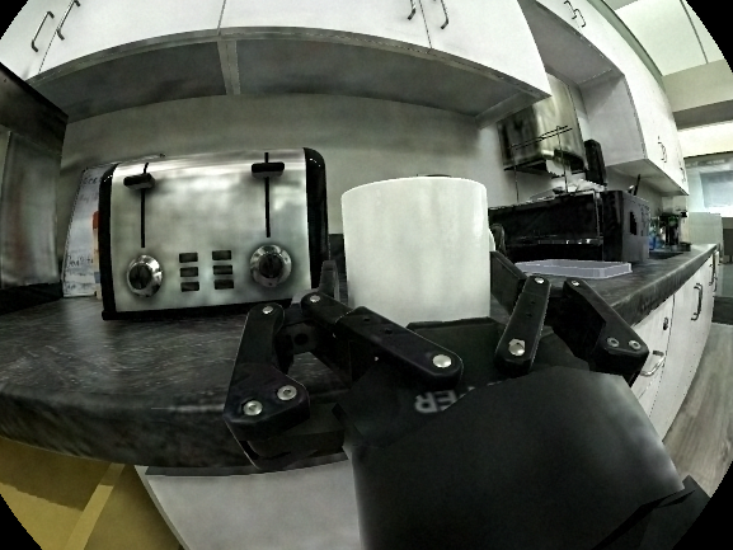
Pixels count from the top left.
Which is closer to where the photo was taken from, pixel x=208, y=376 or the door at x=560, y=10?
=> Pixel x=208, y=376
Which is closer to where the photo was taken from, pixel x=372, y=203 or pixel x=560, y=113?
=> Pixel x=372, y=203
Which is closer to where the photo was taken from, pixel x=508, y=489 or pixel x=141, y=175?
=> Pixel x=508, y=489
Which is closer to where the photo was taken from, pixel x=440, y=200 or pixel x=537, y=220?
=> Pixel x=440, y=200
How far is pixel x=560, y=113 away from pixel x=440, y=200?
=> 1075 mm
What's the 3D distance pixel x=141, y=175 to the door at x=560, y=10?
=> 1459 mm
